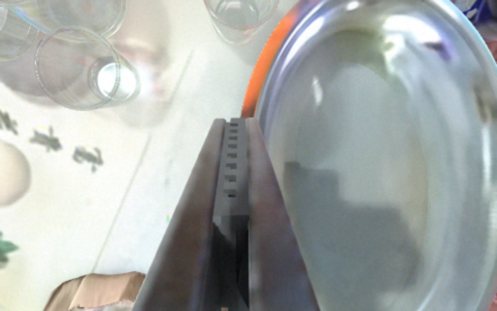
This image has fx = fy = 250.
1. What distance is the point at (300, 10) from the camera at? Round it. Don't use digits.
Seventeen centimetres
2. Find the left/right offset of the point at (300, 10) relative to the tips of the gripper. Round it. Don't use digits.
Four centimetres to the right
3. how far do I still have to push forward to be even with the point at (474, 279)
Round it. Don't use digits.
Eight centimetres
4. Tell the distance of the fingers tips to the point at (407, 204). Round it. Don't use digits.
Twenty-three centimetres
